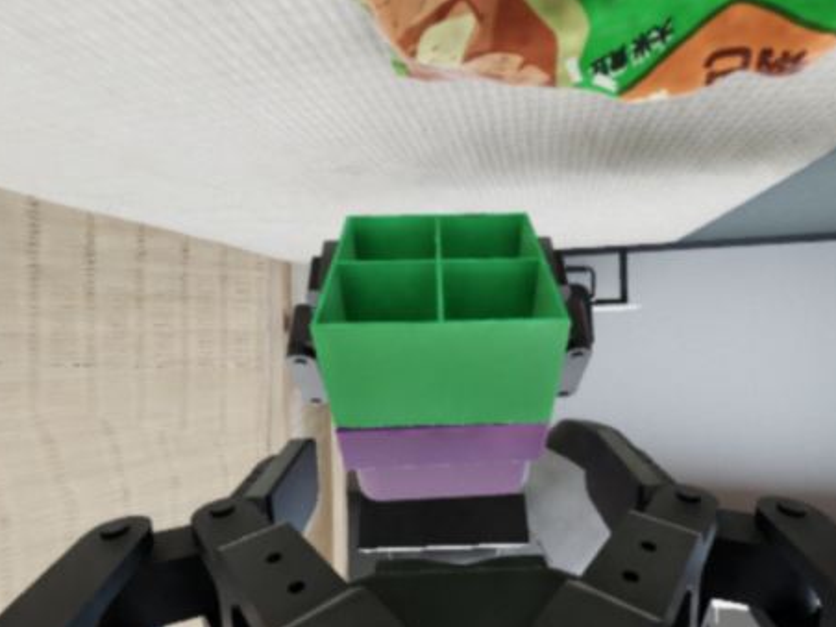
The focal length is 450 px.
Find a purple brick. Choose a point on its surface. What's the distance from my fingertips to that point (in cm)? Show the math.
Where the fingertips would meet: pixel (452, 458), depth ≈ 14.9 cm
Purple brick: pixel (496, 455), depth ≈ 14.1 cm
Ahead = object depth - fingertip depth = 14.1 - 14.9 = -0.8 cm
Right of the fingertips ≈ 1.4 cm
Down from the fingertips ≈ -0.2 cm
Distance = √(ahead² + right² + down²) = √((-0.8)² + 1.4² + (-0.2)²) = 1.6 cm
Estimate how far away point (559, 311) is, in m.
0.11
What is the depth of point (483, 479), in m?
0.15
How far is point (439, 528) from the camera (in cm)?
24.0
